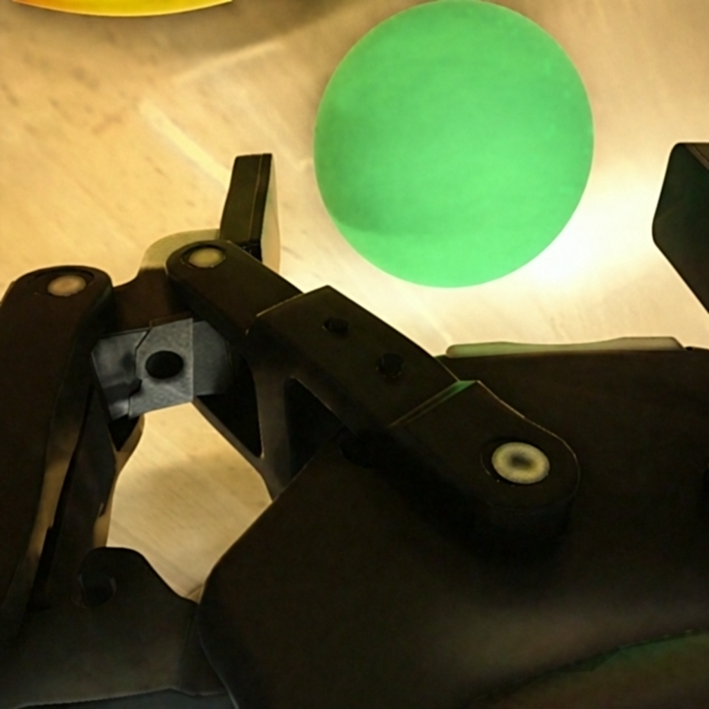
Query: In this picture, how far from the camera is the point at (x=116, y=498) in centimetres? A rough figure will do. Leave out the unit.
Result: 27
Query: Does the point at (x=168, y=65) sit on the left-hand side of the gripper in this picture? (yes/no)
Result: Yes
Query: Find the left/right offset of the point at (x=116, y=498) relative to the tips of the gripper. Report lengths in centimetres. A rough figure will do. Leave out the unit. Count right as positive.
Result: -11
Query: Which way to the point at (x=389, y=21) from the tool tip, left or right?
Result: left
Query: I want to know how far the point at (x=168, y=65) is from the camera. Report lengths in centimetres. A rough figure will do. Leave out the unit.
Result: 18
